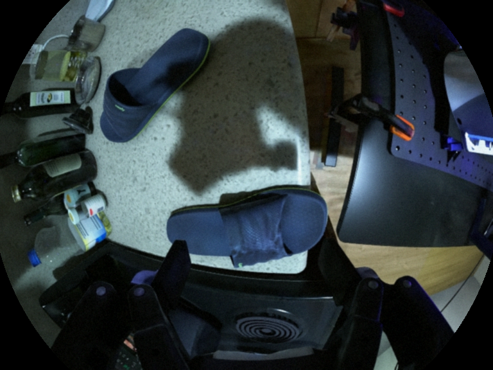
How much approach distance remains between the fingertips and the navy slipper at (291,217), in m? 0.117 metres
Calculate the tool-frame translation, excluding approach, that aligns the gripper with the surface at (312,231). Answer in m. 0.085 metres to the right, 0.062 metres down
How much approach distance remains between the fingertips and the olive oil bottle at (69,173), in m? 0.164 metres
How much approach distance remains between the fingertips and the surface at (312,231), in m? 0.103 metres
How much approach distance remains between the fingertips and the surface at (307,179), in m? 0.136 metres
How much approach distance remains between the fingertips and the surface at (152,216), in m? 0.202 metres
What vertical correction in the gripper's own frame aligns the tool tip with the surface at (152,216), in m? 0.096 metres down
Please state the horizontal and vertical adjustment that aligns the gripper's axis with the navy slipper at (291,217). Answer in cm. 5.6 centimetres to the right, 4.6 centimetres down
